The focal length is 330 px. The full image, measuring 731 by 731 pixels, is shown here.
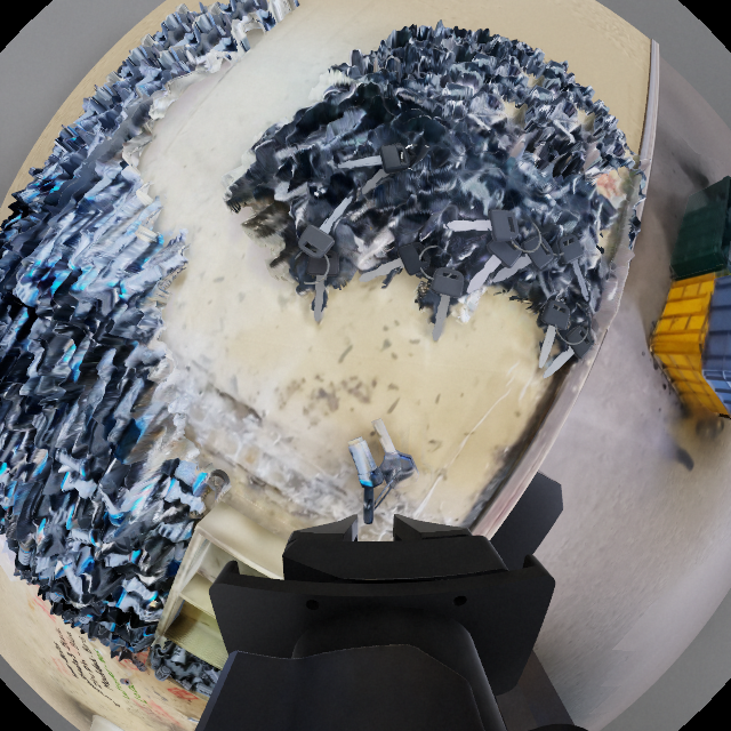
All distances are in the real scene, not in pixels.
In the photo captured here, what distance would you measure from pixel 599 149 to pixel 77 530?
0.527m

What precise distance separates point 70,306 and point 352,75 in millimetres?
287

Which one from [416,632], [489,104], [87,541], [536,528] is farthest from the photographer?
[536,528]

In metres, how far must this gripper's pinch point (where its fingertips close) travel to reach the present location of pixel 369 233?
0.184

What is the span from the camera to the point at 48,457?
0.570 feet

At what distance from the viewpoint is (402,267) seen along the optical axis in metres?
0.216

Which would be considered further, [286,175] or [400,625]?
[286,175]

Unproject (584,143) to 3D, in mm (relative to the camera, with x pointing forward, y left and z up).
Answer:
(197, -190, 192)

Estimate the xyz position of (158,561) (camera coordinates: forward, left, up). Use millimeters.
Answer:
(195, 165, -156)

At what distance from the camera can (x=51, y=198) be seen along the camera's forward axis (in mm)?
188

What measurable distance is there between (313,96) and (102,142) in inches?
8.85

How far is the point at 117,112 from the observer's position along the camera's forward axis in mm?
208

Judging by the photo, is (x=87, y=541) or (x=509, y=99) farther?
(x=509, y=99)

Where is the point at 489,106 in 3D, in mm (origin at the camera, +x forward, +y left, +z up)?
(201, -102, 213)

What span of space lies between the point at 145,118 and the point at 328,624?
1.314 ft

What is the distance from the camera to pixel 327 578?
8.6 cm

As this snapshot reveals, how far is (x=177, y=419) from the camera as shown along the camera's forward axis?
0.220 metres

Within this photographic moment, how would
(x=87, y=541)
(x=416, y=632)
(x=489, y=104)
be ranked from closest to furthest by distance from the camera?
1. (x=416, y=632)
2. (x=87, y=541)
3. (x=489, y=104)

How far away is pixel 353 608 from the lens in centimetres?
7.2

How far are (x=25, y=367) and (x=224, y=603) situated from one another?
27.7 cm

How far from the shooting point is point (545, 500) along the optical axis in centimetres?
80.1

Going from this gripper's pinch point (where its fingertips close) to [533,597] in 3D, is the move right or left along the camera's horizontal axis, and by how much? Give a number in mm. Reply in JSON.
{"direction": "right", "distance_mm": 44}

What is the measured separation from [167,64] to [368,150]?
262mm

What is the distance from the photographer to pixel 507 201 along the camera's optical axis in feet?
0.606

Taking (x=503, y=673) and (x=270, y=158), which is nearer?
(x=503, y=673)

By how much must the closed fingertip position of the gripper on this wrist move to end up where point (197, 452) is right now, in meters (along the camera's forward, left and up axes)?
(0.049, 0.133, 0.025)

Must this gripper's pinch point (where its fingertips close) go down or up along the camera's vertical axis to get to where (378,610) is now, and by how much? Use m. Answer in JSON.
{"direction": "up", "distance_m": 0.026}
